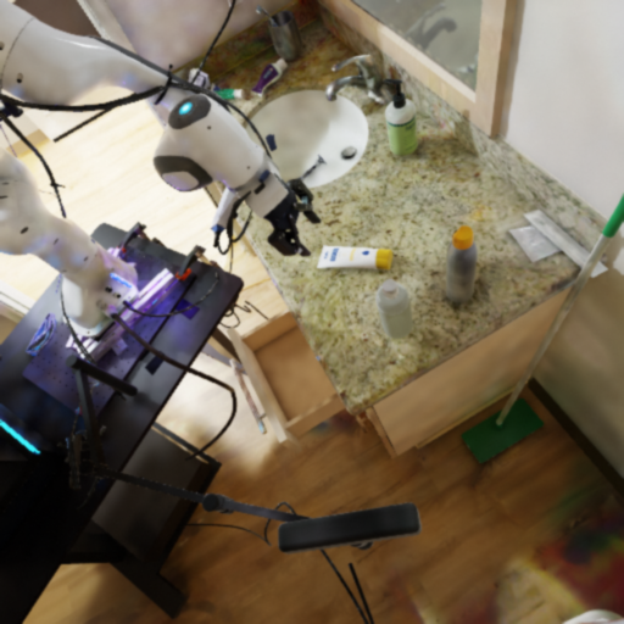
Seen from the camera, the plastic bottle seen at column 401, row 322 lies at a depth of 0.82 metres.
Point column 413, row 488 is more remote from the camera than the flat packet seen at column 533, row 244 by 0.62 metres.
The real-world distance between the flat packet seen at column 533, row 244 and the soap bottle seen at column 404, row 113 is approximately 0.40 metres.
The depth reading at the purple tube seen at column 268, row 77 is 1.34 metres.
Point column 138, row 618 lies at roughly 1.55 metres from the camera.
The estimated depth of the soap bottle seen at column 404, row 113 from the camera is 0.99 metres.
